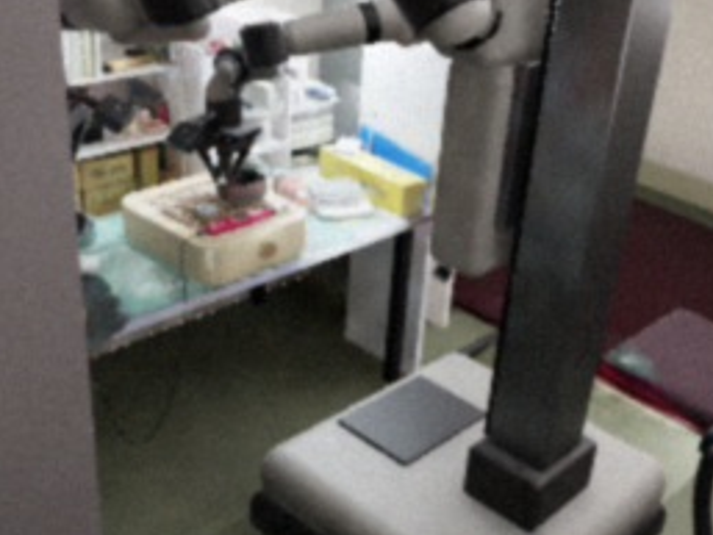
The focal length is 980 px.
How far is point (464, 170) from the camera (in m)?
1.233
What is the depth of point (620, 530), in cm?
145.6
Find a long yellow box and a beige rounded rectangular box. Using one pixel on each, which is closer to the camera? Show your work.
Long yellow box: at (406, 203), depth: about 178.8 cm
Beige rounded rectangular box: at (281, 237), depth: about 154.0 cm
Comparison: 154.0 < 178.8
Closer to the camera: beige rounded rectangular box
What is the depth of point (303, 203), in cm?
173.7
